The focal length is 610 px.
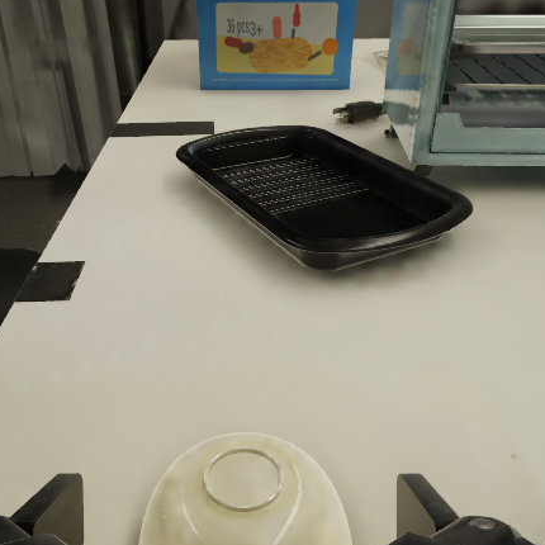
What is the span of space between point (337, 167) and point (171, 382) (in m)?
0.31

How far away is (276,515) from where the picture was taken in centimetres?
19.9

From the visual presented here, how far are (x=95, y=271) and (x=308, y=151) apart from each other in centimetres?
26.9

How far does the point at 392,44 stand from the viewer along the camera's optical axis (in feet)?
2.03

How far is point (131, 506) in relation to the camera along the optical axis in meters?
0.24

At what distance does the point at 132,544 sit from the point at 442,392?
167 mm

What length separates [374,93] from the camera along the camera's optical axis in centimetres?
81.8

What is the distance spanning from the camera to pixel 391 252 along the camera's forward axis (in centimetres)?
42.7

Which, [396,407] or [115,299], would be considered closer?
[396,407]

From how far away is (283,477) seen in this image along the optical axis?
0.21 metres

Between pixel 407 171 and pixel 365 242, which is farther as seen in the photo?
pixel 407 171

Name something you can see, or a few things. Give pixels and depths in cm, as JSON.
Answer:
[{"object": "black ridged tray", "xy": [393, 208], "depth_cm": 49.7}, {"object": "blue cardboard toy box", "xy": [301, 15], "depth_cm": 78.3}]

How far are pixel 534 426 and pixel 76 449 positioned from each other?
0.21 m

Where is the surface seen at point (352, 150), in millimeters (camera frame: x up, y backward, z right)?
(107, -543, 70)

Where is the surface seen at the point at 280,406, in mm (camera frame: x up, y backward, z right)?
(-66, -296, 4)

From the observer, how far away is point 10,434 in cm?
27.7

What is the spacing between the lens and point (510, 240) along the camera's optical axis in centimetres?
45.4

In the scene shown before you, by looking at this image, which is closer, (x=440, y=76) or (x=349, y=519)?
(x=349, y=519)
